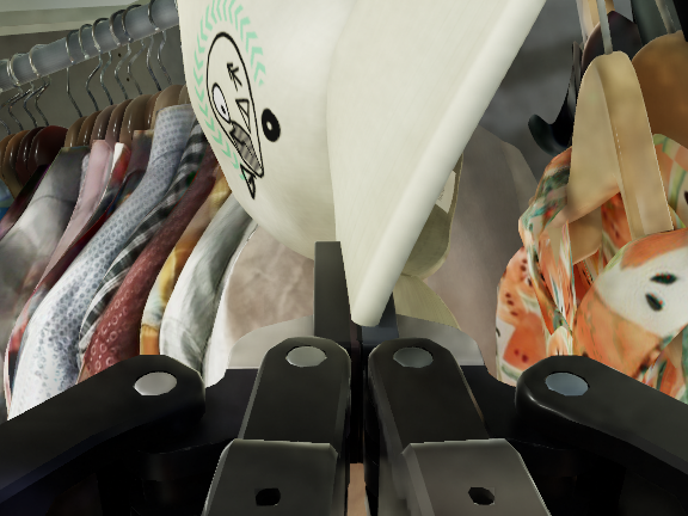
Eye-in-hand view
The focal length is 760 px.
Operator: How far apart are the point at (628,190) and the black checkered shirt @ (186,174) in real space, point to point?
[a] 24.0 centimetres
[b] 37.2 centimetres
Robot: b
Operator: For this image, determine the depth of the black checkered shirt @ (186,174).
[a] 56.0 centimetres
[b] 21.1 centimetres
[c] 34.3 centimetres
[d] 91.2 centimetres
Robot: a
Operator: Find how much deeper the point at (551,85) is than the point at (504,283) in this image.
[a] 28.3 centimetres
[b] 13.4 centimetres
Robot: a
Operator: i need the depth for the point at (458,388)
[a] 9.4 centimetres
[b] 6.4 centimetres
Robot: a
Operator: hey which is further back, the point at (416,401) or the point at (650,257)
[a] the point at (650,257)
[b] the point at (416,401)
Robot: a
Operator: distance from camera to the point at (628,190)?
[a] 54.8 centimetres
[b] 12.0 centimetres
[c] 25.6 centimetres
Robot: c
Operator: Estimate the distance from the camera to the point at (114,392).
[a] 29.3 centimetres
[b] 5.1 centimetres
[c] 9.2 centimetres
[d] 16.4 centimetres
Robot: c
